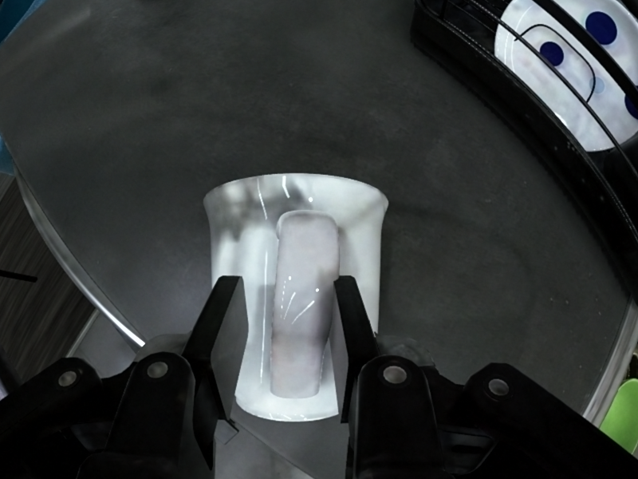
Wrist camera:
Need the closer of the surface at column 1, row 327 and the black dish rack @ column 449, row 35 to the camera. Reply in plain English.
Of the surface at column 1, row 327 and the black dish rack @ column 449, row 35, nearest the camera position is the black dish rack @ column 449, row 35.
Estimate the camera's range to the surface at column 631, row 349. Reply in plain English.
From the lens, the surface at column 631, row 349 is about 19.3 centimetres away.
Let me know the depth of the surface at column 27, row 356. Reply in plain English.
Seen from the camera, the surface at column 27, row 356 lies at a depth of 90.8 centimetres.
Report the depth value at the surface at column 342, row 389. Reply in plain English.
The surface at column 342, row 389 has a depth from the camera of 6.3 centimetres.
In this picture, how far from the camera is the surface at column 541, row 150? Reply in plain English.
In camera coordinates, the surface at column 541, row 150 has a depth of 21.2 centimetres.
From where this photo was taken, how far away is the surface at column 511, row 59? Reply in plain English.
The surface at column 511, row 59 appears at a camera distance of 19.8 centimetres.
